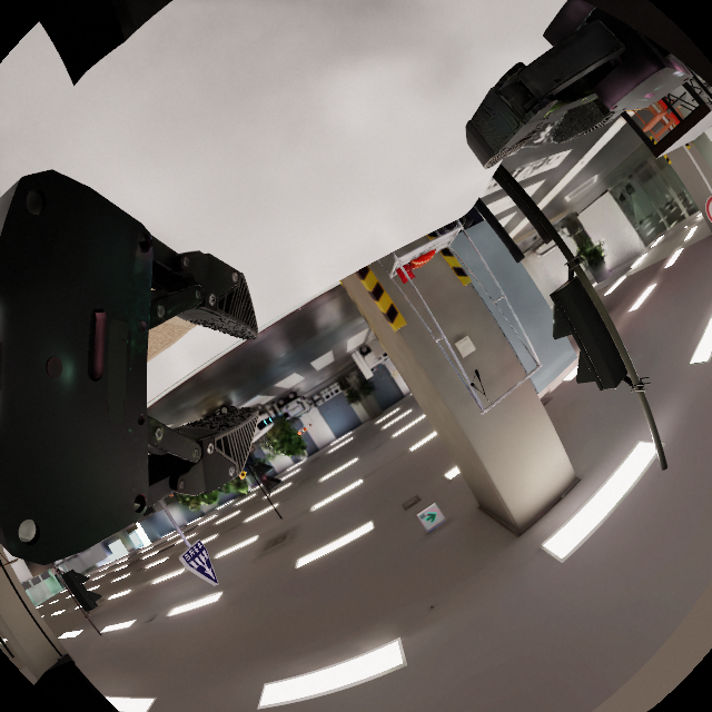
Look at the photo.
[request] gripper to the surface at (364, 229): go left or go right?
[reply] I'm going with right.
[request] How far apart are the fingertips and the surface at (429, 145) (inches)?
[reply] The gap is 13.5 inches.
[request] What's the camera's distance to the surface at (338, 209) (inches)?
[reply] 14.7 inches.
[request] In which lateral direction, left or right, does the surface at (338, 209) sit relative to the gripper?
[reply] right
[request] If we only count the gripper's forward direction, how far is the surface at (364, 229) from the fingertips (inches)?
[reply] 10.3 inches forward.
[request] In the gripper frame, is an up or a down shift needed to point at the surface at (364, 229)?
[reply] You'd move up.
